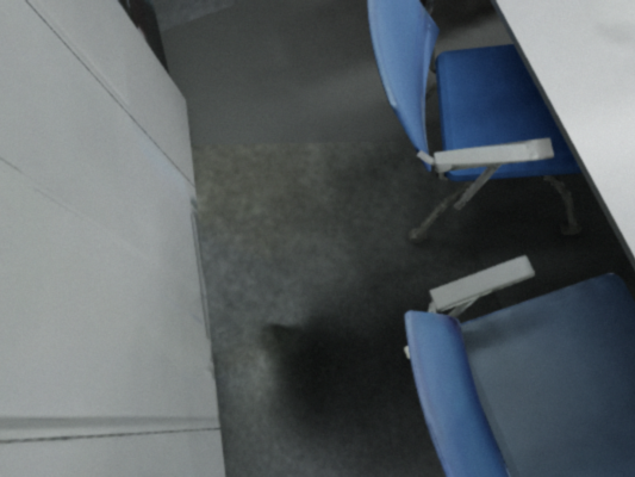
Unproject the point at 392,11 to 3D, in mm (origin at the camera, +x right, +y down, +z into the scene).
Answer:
(181, -543, 1291)

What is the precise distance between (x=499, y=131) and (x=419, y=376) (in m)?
0.856

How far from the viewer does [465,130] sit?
1.521 meters

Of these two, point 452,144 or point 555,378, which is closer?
point 555,378

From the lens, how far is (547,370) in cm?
128.7

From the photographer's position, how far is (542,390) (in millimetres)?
1274

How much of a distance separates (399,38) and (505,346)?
2.605 ft

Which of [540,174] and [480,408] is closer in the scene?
[480,408]

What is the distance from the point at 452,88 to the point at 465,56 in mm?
116

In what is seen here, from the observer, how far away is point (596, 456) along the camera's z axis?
1214 millimetres

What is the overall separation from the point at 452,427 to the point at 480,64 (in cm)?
107.3

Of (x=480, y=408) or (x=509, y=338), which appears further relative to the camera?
(x=509, y=338)

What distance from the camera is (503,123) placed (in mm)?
1510

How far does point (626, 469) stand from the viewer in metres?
1.197

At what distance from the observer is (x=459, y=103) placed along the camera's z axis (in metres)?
1.552

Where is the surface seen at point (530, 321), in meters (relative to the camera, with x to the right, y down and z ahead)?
(0.524, 0.203, 1.328)

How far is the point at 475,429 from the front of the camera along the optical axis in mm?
1087

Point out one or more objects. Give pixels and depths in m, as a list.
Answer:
- chair (471, 82): 1.567 m
